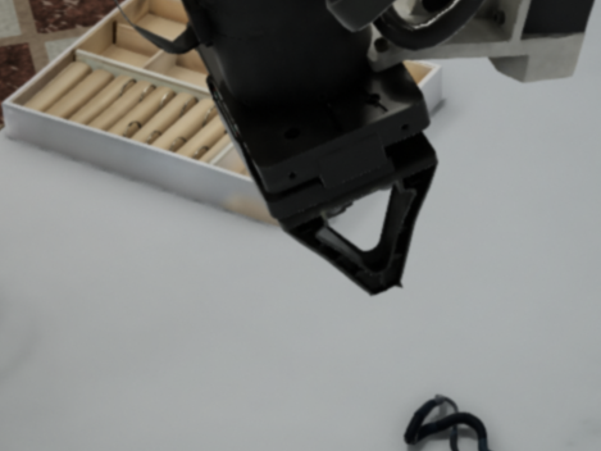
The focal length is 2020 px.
When point (552,63) and the black cord bracelet seen at (415,432) are compared by camera distance, the farther is the black cord bracelet seen at (415,432).
The actual distance between point (155,78) and the black cord bracelet seen at (415,432) is close to 33.2 cm.
Point (458,36) lies at roughly 73.5 cm from the camera.
Given point (258,9) and point (155,78), the farther one from the lens is point (155,78).
When point (383,268) and point (350,7) are compared by distance to the camera, the closer is point (350,7).
